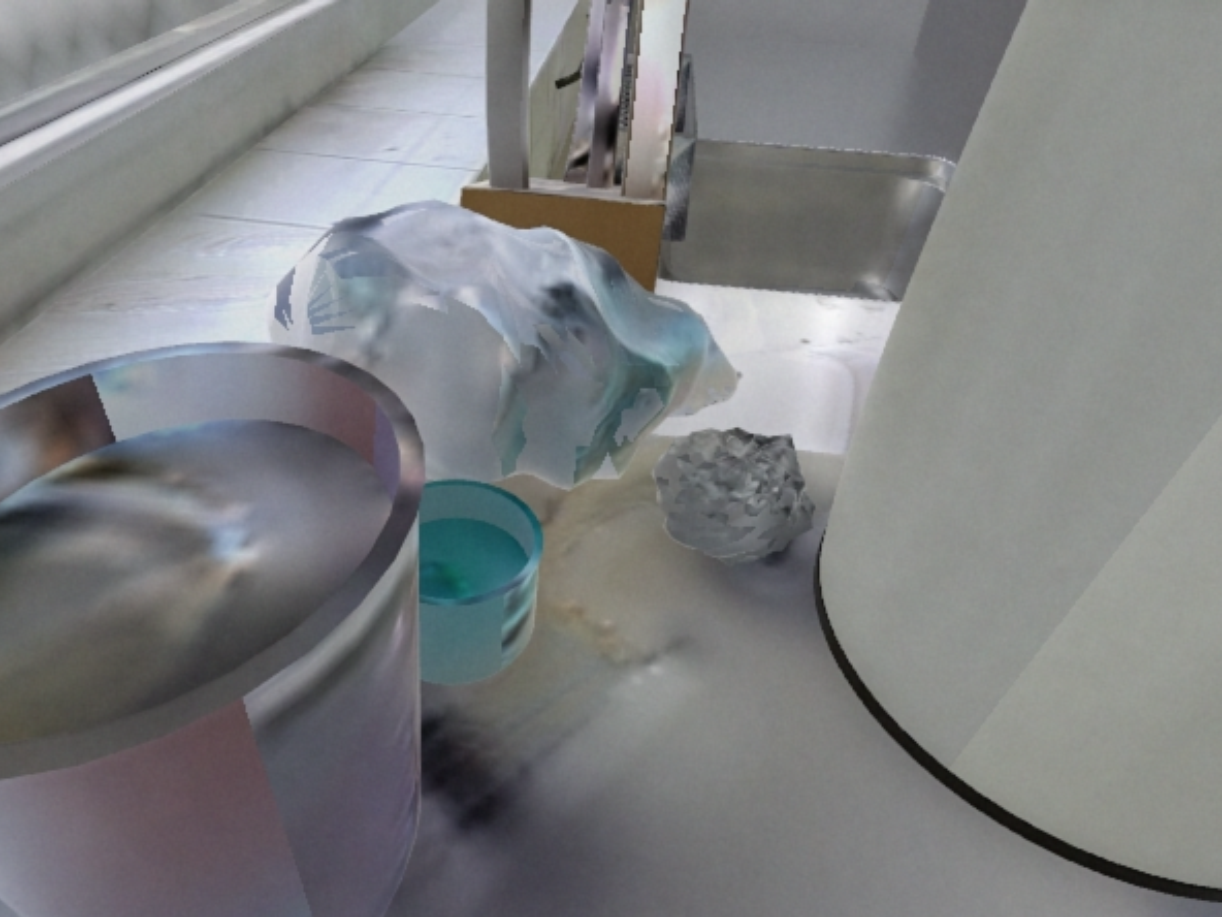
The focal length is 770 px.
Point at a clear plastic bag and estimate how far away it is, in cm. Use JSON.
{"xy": [424, 312], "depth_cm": 16.6}
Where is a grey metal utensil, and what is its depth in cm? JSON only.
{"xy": [510, 48], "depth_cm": 27.4}
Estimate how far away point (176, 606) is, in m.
0.093
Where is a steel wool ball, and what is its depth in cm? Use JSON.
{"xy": [702, 486], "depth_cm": 21.9}
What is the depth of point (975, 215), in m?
0.141
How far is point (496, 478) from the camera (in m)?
0.200
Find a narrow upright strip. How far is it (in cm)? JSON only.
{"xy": [612, 85], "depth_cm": 33.7}
